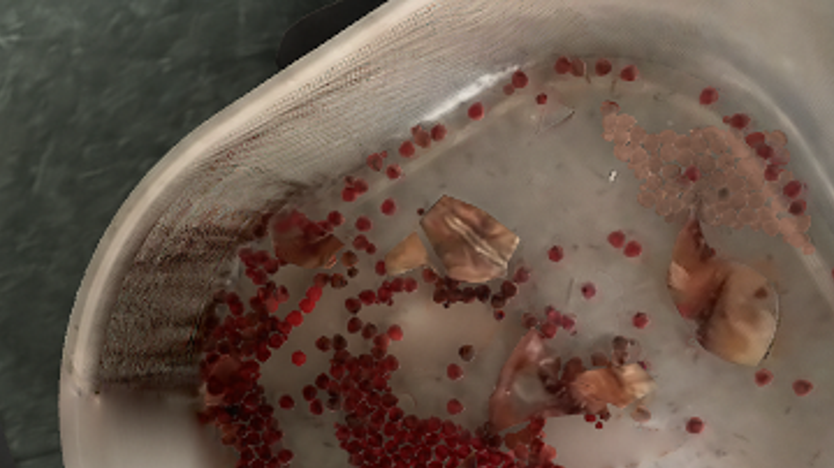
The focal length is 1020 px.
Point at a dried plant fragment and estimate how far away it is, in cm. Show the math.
Position in the image: (313, 253)
Edge pixels: (269, 221), (328, 261)
Apparent span = sqrt((328 - 269)**2 + (261 - 221)**2) = 71 px
True span ~ 2.0 cm
Depth = focal length * true span / apparent span = 1020 * 2.0 / 71 = 28.7 cm
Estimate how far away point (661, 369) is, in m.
0.284
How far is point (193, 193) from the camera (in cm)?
23.6
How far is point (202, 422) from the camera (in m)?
0.300
